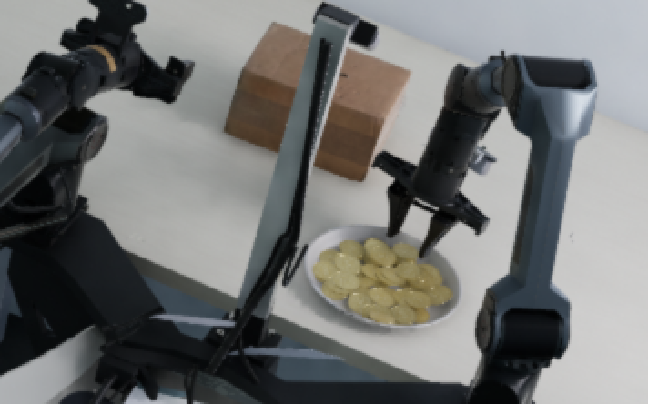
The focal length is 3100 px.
How far is the white plate located at [313, 252] from me, looking through this camera?
12.6 feet
What distance separates the surface at [75, 150] from the camera?
11.9 feet
What distance separates the surface at [75, 310] from the camera?
12.2 feet
Kindly provide the distance between the surface at [75, 310] and the white plate located at [313, 252].
1.1 feet
Figure out whether the surface at [408, 4] or the surface at [286, 148] is nearer the camera.
the surface at [286, 148]
Give me the depth of the surface at [546, 372].
12.4 feet
Estimate the distance from the camera to the surface at [201, 230].
12.6 feet
Tell me how far it is between the surface at [286, 148] and the surface at [408, 4].
2.8 feet
